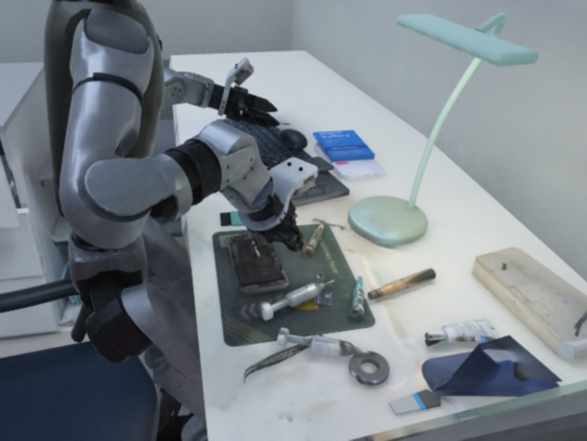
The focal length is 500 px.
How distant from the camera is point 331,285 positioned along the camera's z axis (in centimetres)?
74.5

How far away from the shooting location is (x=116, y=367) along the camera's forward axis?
963 mm

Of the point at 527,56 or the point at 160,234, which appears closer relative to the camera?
the point at 527,56

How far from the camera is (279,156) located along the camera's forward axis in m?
1.076

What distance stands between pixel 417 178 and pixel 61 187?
61.2cm

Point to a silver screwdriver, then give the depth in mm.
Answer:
[307,295], 704 mm

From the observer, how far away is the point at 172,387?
0.801m

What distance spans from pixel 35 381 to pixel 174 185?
0.688 metres

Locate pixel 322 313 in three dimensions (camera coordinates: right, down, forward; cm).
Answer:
(4.0, 12.9, 69.8)

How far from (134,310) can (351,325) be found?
0.314 metres

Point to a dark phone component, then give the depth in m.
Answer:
(245, 269), 0.765 m

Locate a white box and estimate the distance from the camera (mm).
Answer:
[356, 167], 1061 mm

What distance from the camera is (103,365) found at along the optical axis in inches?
38.12

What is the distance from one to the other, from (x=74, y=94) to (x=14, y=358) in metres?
0.712

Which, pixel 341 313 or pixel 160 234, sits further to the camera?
pixel 160 234

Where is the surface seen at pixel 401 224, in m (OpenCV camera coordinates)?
(0.184, 0.007, 0.859)

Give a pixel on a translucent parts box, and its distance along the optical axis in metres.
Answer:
(556, 319), 0.662 metres

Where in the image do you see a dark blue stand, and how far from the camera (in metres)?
[482,375], 0.573 metres

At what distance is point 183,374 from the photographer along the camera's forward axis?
791 millimetres

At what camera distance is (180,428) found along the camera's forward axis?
4.182 ft

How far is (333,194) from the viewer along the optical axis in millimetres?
964

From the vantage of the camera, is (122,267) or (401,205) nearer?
(122,267)
